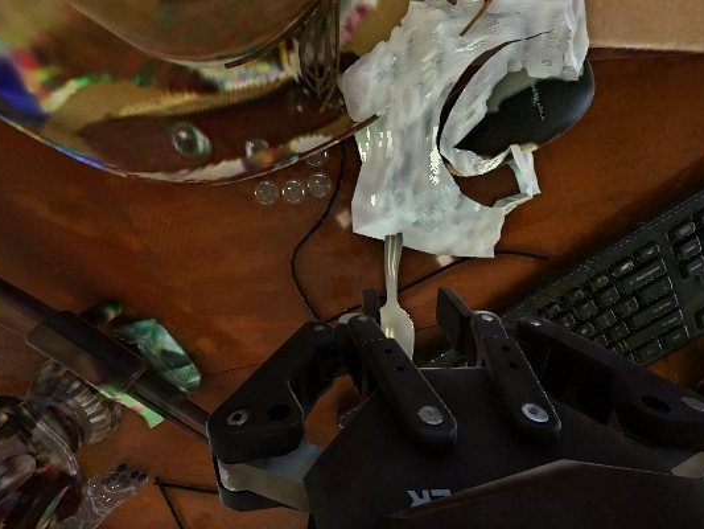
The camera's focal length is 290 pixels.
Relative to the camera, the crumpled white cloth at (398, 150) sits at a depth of 0.183 meters.
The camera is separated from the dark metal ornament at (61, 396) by 0.236 meters.
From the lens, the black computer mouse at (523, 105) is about 0.168 meters away.
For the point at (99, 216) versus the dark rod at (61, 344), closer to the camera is the dark rod at (61, 344).
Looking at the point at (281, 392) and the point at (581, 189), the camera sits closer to the point at (281, 392).
